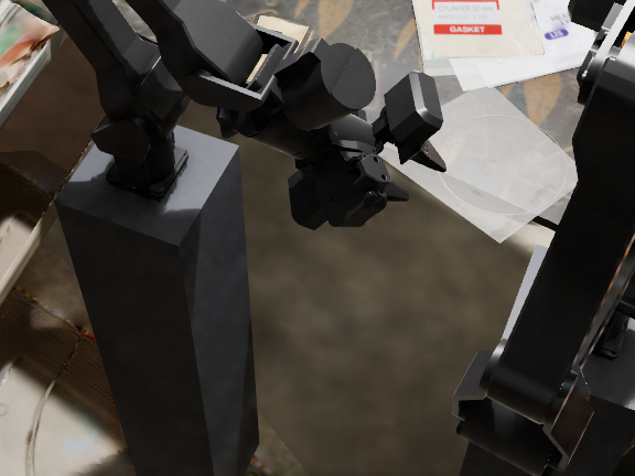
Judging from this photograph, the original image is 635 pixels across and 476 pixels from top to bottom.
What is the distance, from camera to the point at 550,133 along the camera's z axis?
3.757ft

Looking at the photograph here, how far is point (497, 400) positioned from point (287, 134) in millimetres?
365

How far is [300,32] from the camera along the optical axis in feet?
4.022

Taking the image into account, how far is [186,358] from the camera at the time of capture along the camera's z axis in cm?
124.8

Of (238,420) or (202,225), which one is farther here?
(238,420)

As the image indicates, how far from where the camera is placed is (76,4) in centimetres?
91.7

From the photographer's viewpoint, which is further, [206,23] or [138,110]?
[138,110]

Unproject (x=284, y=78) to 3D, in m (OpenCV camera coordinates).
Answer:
(-0.027, -0.132, 0.898)

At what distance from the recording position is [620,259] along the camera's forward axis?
596mm

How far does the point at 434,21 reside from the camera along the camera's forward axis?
122.1 centimetres

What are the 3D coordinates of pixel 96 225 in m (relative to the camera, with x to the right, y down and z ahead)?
(-0.223, -0.013, 1.090)

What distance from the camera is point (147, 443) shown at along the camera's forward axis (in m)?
1.515

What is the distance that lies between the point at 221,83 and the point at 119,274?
0.337 m

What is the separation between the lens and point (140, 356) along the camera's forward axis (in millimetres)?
1295

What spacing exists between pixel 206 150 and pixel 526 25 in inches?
15.34

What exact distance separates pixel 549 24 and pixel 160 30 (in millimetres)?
519

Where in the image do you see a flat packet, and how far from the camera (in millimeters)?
(474, 80), 1177 millimeters

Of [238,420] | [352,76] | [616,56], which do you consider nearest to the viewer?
[616,56]
